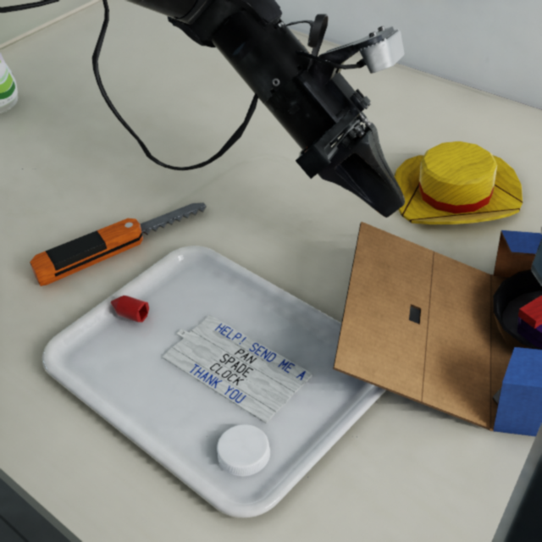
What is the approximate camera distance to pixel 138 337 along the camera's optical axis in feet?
2.342

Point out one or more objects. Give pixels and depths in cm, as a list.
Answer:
- letter [235, 376]: 67.0 cm
- red pointed cylinder [138, 309]: 71.4 cm
- saw [53, 267]: 76.9 cm
- cardboard packaging [456, 373]: 64.6 cm
- hat [454, 192]: 79.4 cm
- white bottle cap [246, 445]: 60.9 cm

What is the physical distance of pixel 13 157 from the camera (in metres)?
0.944

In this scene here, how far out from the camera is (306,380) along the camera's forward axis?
663 millimetres

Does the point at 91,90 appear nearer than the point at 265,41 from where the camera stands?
No

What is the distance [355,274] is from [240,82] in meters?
0.447

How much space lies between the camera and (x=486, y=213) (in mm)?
803

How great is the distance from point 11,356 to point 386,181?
14.27 inches

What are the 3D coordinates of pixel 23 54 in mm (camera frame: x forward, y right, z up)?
(1136, -349, 305)

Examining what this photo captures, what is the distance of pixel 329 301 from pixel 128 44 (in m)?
0.590

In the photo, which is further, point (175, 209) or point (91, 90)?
point (91, 90)

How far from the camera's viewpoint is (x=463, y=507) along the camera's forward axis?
0.575 m

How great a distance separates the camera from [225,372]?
67.4cm

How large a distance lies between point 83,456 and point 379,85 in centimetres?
60.8

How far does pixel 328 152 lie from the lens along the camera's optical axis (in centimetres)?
65.4

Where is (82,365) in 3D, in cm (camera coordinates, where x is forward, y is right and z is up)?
(69.4, -16.2, -8.1)

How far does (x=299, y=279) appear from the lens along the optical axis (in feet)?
2.492

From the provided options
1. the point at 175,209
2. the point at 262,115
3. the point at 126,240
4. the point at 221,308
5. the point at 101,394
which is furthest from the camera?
the point at 262,115
